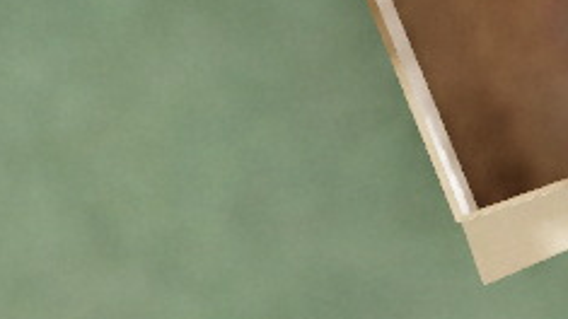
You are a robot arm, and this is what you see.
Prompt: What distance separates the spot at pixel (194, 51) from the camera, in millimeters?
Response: 962

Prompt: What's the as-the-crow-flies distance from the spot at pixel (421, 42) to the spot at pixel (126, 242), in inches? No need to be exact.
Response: 13

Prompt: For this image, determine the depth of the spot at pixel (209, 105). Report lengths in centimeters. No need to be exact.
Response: 96

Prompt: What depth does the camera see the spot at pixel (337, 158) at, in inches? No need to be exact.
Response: 37

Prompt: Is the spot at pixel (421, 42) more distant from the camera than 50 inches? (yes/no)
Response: no

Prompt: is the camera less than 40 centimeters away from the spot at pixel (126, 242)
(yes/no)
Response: no

